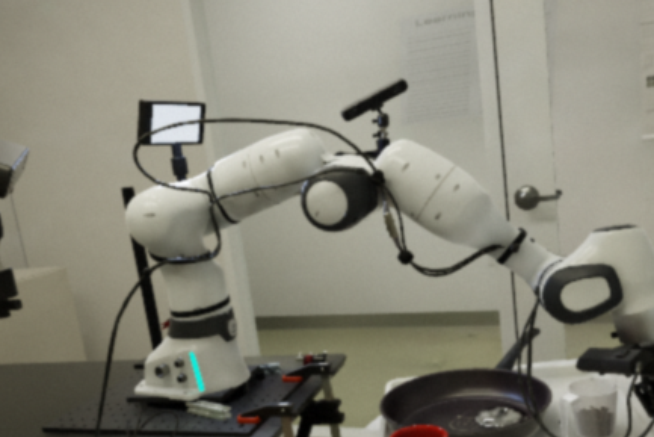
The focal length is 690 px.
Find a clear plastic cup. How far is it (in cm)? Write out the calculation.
Location: (589, 399)
Opposite edges: (558, 409), (615, 409)
Size in pixels = 615 - 558 = 57 px
Actual size ~ 9.3 cm
Depth = focal length * actual size / size in pixels = 690 * 9.3 / 57 = 112.6 cm
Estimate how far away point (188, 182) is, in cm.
126.0
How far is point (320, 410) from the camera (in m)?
1.365
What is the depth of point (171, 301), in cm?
127.7
